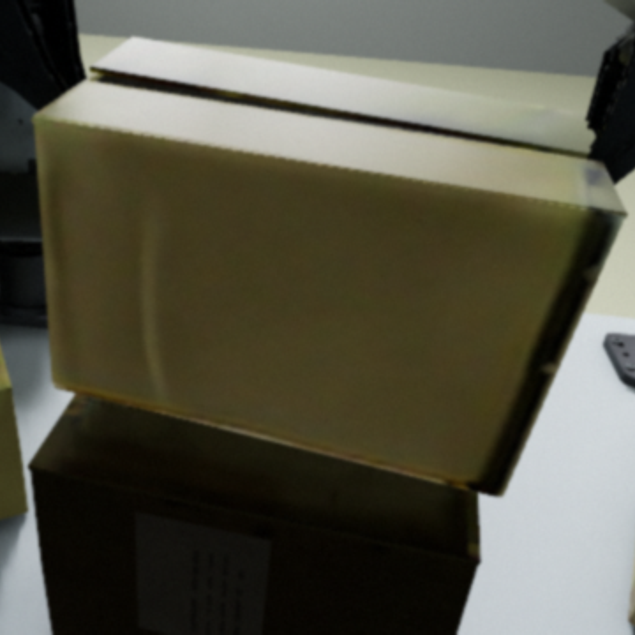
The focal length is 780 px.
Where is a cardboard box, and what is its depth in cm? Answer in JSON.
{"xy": [157, 209], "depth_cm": 29.2}
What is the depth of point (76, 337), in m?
0.336
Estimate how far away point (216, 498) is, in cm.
34.6
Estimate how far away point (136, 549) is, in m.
0.371
